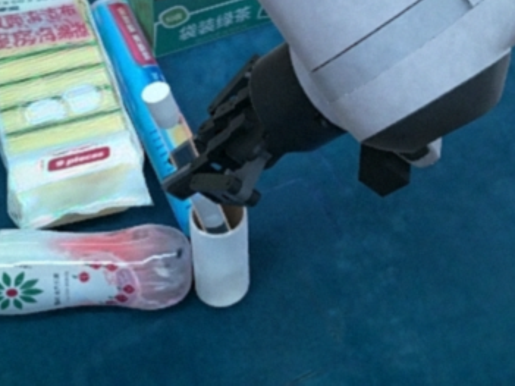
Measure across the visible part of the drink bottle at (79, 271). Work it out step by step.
True size ≈ 5.7 cm
Endpoints: (78, 233), (80, 305)
Size in pixels = sqrt((80 - 78)^2 + (305 - 233)^2) = 72 px
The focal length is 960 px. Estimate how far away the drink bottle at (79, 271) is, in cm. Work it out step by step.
Depth = focal length * true size / size in pixels = 960 * 5.7 / 72 = 76.0 cm
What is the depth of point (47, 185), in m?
0.80
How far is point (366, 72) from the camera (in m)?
0.48
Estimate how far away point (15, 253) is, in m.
0.75
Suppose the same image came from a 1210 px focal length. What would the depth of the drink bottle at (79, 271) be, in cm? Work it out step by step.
Depth = focal length * true size / size in pixels = 1210 * 5.7 / 72 = 95.8 cm
